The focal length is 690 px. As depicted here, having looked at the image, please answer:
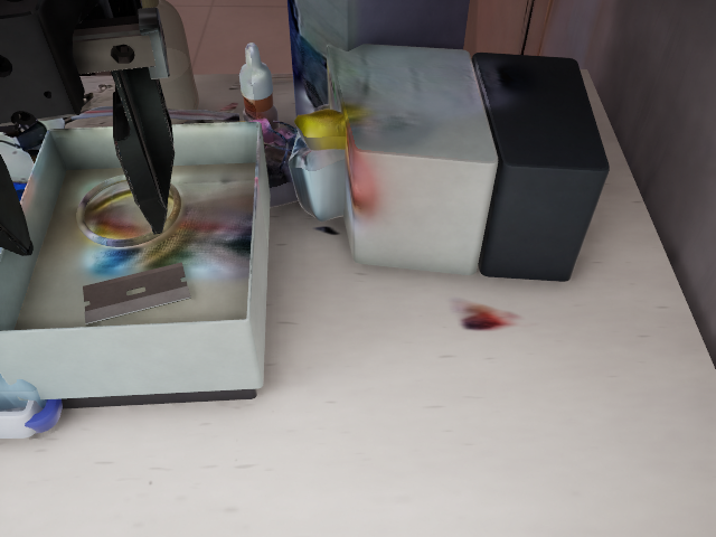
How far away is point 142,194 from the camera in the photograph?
0.725ft

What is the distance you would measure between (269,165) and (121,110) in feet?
0.408

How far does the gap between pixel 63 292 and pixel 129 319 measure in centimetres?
3.1

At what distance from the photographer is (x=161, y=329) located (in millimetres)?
232

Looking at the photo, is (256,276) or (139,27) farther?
(256,276)

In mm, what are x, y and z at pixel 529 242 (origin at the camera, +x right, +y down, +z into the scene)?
(74, -11, 299)

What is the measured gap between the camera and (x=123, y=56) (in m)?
0.182

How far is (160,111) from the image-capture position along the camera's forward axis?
0.207m

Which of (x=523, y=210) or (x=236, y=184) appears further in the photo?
(x=236, y=184)

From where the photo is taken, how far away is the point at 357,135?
280 mm

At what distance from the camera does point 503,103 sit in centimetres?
29.5

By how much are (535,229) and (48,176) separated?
20.9 centimetres

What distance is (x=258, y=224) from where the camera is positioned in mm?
275

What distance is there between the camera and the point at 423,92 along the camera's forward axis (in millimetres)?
300

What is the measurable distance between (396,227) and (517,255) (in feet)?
0.181

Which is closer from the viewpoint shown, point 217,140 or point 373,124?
point 373,124

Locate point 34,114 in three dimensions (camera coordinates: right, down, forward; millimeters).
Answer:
(-80, -38, 171)
